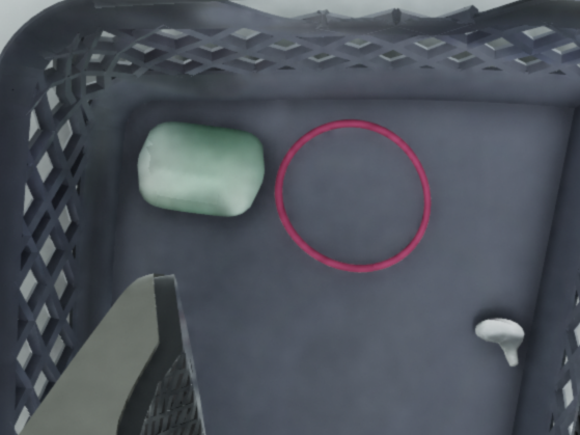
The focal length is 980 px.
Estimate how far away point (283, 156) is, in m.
0.27
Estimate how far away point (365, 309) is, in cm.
28.2
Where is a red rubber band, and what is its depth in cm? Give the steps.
Pixel: (360, 267)
Edges: (274, 195), (430, 195)
Apparent span = 430 - 274 = 156 px
Actual span ≈ 4.3 cm
Distance from the camera = focal length × actual span / apparent span = 980 × 4.3 / 156 = 27.0 cm
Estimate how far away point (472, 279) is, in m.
0.28
